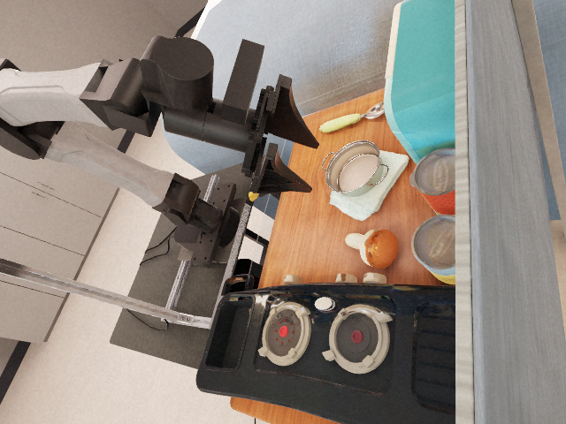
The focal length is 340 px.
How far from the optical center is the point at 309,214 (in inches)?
23.96

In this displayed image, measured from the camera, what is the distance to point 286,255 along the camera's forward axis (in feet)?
1.968

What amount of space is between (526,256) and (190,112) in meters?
0.357

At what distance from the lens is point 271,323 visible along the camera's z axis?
493 millimetres

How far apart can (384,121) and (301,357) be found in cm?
41.3

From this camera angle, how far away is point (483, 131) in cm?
14.7

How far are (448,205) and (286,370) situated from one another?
0.957ft

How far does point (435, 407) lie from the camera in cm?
32.0

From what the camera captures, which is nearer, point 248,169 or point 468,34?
point 468,34

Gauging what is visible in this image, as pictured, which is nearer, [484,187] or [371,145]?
[484,187]

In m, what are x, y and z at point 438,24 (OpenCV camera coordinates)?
(0.183, -0.221, 0.395)

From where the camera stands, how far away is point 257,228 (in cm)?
179.9

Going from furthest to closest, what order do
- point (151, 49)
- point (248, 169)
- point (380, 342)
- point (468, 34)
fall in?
point (248, 169) → point (380, 342) → point (151, 49) → point (468, 34)

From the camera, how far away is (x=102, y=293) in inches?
24.59

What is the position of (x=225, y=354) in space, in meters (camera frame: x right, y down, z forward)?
(-0.096, 0.240, 0.569)

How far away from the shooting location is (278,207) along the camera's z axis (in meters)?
0.677

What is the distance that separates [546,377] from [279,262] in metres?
0.431
